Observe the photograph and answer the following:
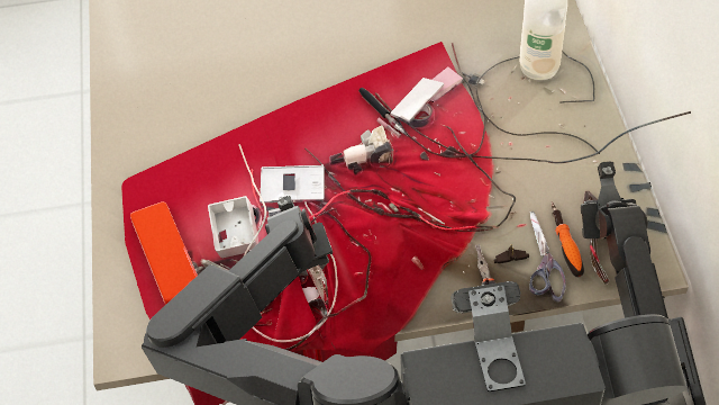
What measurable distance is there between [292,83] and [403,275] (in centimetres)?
55.7

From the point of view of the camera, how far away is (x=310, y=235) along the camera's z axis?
6.676 ft

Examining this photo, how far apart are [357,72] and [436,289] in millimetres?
589

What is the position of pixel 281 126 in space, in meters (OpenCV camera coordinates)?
(-0.164, -0.159, 2.441)

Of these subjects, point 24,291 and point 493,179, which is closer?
point 493,179

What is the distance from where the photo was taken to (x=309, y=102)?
2.479 meters

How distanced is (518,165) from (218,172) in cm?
60.8

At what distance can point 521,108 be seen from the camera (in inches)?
96.25

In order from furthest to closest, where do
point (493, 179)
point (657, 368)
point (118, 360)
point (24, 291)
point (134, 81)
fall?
point (24, 291) → point (134, 81) → point (493, 179) → point (118, 360) → point (657, 368)

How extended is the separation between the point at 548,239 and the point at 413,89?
17.81 inches

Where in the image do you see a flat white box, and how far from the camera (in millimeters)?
[415,100], 2432 millimeters

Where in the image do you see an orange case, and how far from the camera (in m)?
(163,228), 2.253 m

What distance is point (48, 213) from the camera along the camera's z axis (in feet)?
10.908

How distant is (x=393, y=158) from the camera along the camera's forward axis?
237.3 cm

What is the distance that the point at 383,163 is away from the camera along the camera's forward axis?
2.327 m

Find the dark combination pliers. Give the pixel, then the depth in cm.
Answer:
(594, 255), 217.6 cm

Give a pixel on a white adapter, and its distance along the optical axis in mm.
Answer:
[349,153], 2359 mm

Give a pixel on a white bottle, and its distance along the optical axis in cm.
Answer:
[537,59], 243.6 cm

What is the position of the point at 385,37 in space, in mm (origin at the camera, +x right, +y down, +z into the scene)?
(59, -366, 2593)

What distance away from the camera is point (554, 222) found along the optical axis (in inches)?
88.90

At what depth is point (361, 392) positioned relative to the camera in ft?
5.130

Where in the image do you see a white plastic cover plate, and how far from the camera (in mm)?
[306, 173], 2332 mm

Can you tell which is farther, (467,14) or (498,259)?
(467,14)
